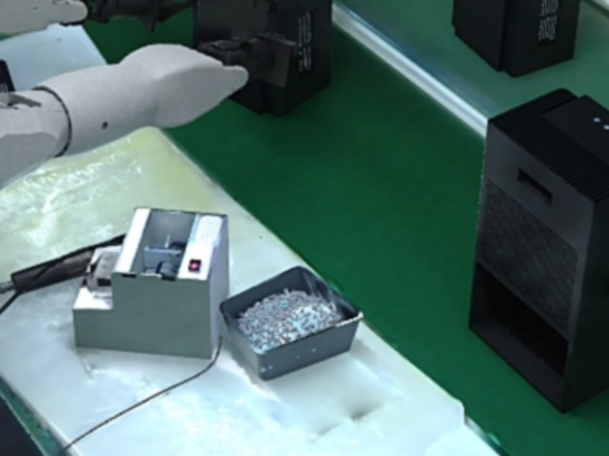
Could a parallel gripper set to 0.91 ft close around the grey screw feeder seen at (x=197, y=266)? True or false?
True.

